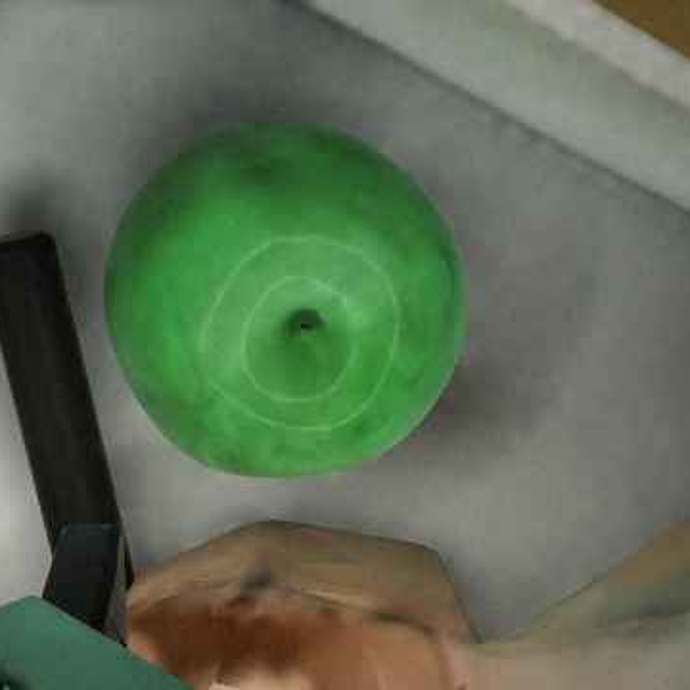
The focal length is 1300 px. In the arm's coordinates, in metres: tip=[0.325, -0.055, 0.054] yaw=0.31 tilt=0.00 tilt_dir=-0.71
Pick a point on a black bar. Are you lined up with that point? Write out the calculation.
Black bar: at (77, 447)
Where the gripper would land: (374, 367)
Gap right in the image: about -0.063 m
Gap up in the image: about -0.036 m
Image right, in the arm's axes = (cos(yaw), sin(yaw)) = (cos(0.31), sin(0.31)) = (0.952, 0.305)
Image up, in the arm's axes = (-sin(yaw), cos(yaw)) = (-0.305, 0.952)
Move = gap right * image right + gap up * image up = -0.063 * (0.952, 0.305) + (-0.036) * (-0.305, 0.952) = (-0.049, -0.053) m
Goal = tip + move = (0.325, -0.055) + (-0.049, -0.053) = (0.276, -0.108) m
Length of the move = sqrt((-0.049)^2 + (-0.053)^2) = 0.072 m
Lined up (within 0.02 m)? 0.072 >= 0.02, so no
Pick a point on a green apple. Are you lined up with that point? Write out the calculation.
Green apple: at (336, 288)
Where the gripper would land: (374, 367)
Gap right in the image: about -0.008 m
Gap up in the image: about 0.015 m
Image right, in the arm's axes = (cos(yaw), sin(yaw)) = (cos(0.31), sin(0.31)) = (0.952, 0.305)
Image up, in the arm's axes = (-sin(yaw), cos(yaw)) = (-0.305, 0.952)
Move = gap right * image right + gap up * image up = -0.008 * (0.952, 0.305) + 0.015 * (-0.305, 0.952) = (-0.012, 0.012) m
Goal = tip + move = (0.325, -0.055) + (-0.012, 0.012) = (0.313, -0.043) m
Length of the move = sqrt((-0.012)^2 + 0.012^2) = 0.017 m
Lined up (within 0.02 m)? 0.017 < 0.02, so yes
